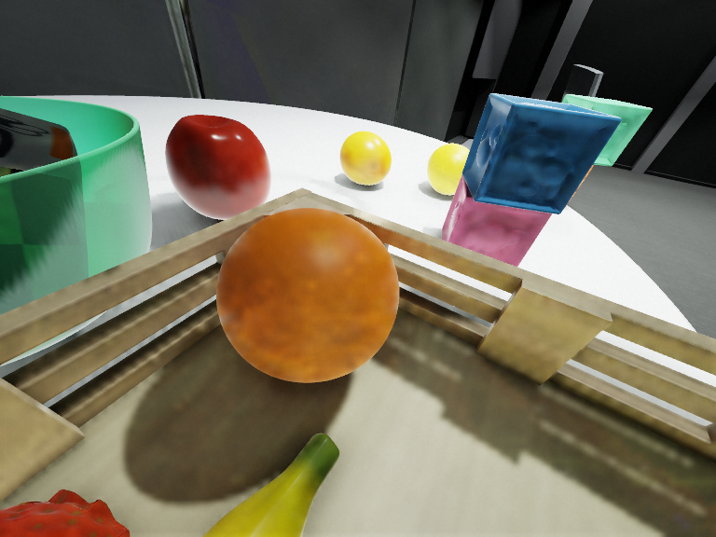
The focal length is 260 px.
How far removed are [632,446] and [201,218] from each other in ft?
0.97

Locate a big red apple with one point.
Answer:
(226, 156)

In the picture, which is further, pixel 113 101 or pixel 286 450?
pixel 113 101

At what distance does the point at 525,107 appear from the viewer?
132mm

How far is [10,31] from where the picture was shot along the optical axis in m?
0.52

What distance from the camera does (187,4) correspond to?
29.02 inches

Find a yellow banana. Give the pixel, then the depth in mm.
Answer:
[291,490], 69 mm

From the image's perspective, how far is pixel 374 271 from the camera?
86 millimetres

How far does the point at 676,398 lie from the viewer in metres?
0.10

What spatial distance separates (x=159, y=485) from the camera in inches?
3.28

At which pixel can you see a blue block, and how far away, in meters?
(517,139), 0.144 meters

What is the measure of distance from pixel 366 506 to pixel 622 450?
0.11 metres

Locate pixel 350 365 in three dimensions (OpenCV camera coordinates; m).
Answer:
(-0.003, 0.034, 0.089)

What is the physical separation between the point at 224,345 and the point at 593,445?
0.17m

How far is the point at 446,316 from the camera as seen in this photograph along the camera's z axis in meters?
0.14

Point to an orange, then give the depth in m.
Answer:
[286,278], 0.077 m

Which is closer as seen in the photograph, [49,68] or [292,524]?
[292,524]

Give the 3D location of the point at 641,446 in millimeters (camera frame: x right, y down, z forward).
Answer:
(117, 73, 106)

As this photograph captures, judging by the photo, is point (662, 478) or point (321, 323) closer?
point (321, 323)

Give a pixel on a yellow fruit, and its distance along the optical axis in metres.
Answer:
(365,163), 0.276 metres

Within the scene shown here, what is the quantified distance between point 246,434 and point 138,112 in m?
0.64

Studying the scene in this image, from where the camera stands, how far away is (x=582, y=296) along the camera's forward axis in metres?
0.10
